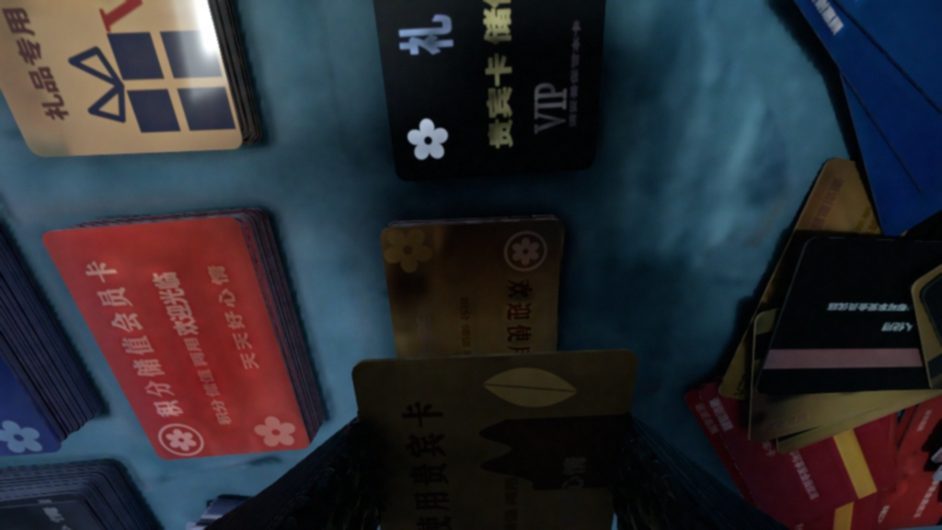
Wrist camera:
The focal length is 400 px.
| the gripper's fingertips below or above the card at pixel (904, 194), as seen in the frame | below |
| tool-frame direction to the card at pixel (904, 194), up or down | up |
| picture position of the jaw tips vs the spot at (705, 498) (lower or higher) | higher |
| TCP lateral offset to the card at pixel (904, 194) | right 12 centimetres |
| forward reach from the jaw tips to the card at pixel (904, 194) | 6 centimetres |
